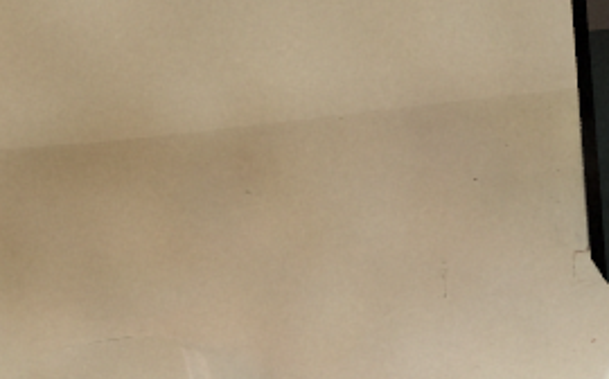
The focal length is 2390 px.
Q: The point at x=596, y=197 — depth (m)? Leave out the unit.
A: 2.89
Q: How far is the point at x=603, y=7 to the point at x=596, y=197 (m)? Leave out the unit.
A: 0.24
Q: Give me the range from the camera to the point at x=596, y=195. [m] Leave out the unit.
A: 2.89
Q: If I'm looking through this camera, how far away is the point at x=603, y=7 (m)? Leave out the unit.
A: 2.81
Q: Tell me how far into the scene the point at x=596, y=204 sits, measured from the camera. [m] Leave out the unit.
A: 2.90
